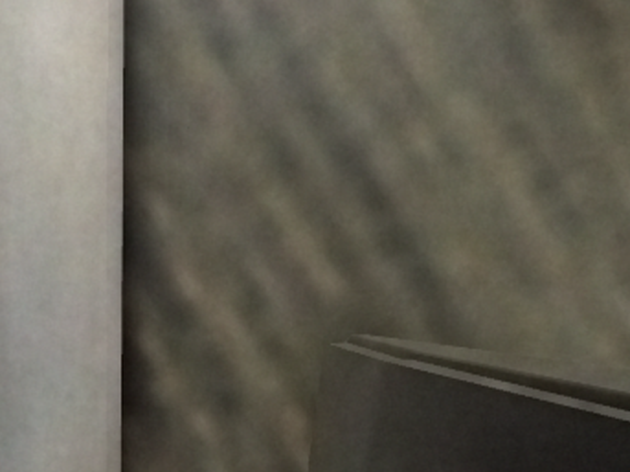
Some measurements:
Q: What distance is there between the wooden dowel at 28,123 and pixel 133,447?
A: 24 millimetres
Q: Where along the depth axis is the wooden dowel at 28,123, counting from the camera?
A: 97 millimetres
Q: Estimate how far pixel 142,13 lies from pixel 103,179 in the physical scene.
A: 12 millimetres
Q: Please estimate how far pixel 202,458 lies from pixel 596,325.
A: 25 millimetres
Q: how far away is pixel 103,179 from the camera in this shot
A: 100 millimetres
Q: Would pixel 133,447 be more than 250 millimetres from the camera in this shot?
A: nope
